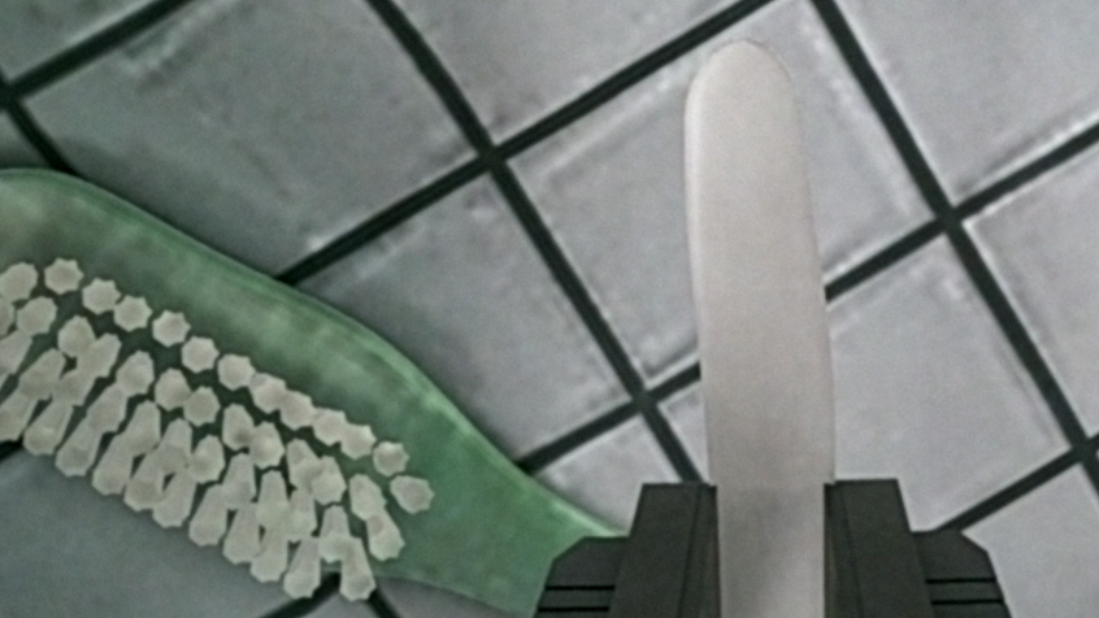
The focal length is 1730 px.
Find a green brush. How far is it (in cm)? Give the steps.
Position in the image: (312, 473)
Edges: (198, 544), (326, 306)
Size in pixels = √((326 - 198)² + (544 - 306)²) = 270 px
Actual size ≈ 3.4 cm
Distance from the camera = focal length · actual size / size in pixels = 1730 · 3.4 / 270 = 21.8 cm
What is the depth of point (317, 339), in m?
0.23
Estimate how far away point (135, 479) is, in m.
0.22
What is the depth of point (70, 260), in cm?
22.0
